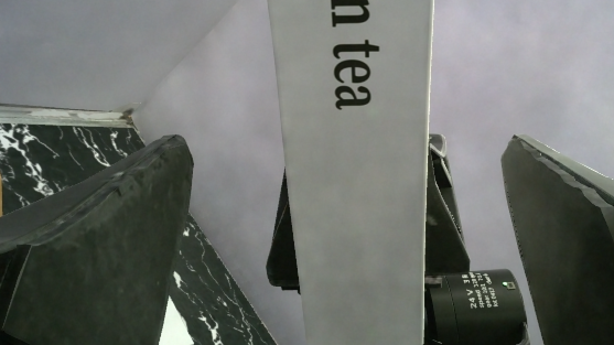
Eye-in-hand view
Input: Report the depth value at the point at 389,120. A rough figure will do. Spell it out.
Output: sixteen centimetres
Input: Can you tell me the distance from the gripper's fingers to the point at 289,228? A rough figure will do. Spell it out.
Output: twelve centimetres
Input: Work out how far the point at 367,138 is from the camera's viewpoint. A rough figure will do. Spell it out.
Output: sixteen centimetres
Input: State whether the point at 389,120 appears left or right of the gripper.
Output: right
